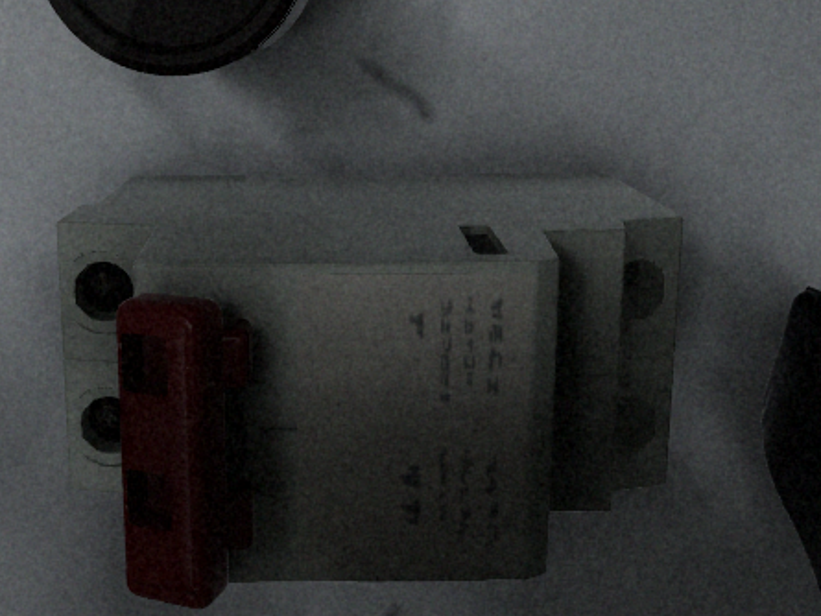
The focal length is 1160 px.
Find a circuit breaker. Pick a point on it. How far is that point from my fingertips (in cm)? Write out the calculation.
Where the fingertips would meet: pixel (382, 354), depth ≈ 14.5 cm
Circuit breaker: pixel (264, 340), depth ≈ 11.1 cm
Ahead = object depth - fingertip depth = 11.1 - 14.5 = -3.4 cm
Right of the fingertips ≈ -1.3 cm
Down from the fingertips ≈ -0.4 cm
Total distance = sqrt(ahead^2 + right^2 + down^2) = sqrt((-3.4)^2 + (-1.3)^2 + (-0.4)^2) = 3.7 cm
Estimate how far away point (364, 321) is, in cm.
11.0
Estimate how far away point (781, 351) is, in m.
0.145
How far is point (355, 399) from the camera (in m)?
0.112
